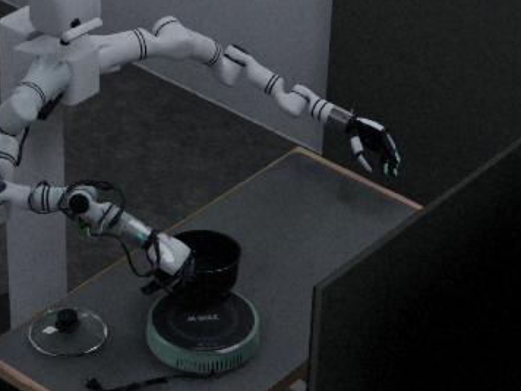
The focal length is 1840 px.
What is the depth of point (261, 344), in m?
4.485
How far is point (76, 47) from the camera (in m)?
4.714
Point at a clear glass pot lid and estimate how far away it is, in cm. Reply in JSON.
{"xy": [53, 330], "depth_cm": 446.9}
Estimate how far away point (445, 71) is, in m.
5.866
